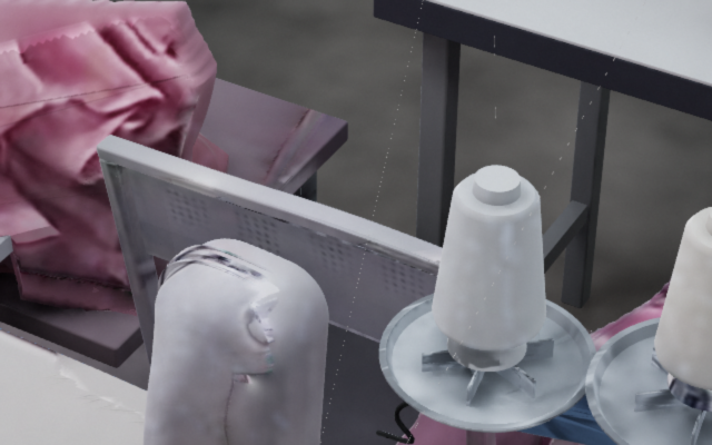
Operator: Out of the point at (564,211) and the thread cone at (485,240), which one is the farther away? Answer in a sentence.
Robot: The point at (564,211) is further.
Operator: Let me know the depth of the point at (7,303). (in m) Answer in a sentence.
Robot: The depth is 2.02 m.
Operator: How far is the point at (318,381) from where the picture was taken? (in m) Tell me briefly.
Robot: Roughly 1.48 m from the viewpoint.
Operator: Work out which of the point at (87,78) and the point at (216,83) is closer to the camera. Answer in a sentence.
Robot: The point at (87,78) is closest.
